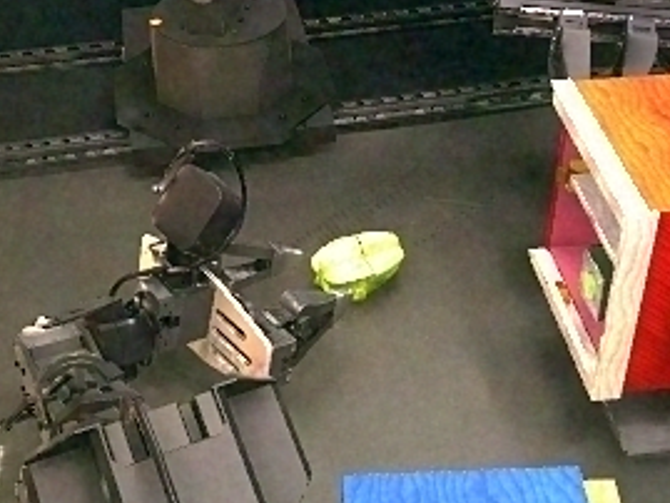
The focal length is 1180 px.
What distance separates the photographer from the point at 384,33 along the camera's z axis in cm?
124.0

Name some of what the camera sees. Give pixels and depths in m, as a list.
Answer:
- green star fruit [344,265]: 0.896 m

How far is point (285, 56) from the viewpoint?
41.70 inches

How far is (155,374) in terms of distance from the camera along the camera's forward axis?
2.827 feet

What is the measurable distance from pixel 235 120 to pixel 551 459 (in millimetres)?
427

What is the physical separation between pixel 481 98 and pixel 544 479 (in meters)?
0.538

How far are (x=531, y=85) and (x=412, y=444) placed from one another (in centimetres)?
44.3

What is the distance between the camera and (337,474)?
788mm

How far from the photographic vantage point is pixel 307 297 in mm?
805

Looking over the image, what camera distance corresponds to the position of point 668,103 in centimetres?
74.8

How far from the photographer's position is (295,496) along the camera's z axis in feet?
1.378

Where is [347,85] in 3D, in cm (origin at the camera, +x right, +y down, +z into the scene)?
(1.2, -16.5, 116.9)

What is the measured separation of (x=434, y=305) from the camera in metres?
0.914

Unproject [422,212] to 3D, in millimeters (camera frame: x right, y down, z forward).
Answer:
(73, -33, 1003)
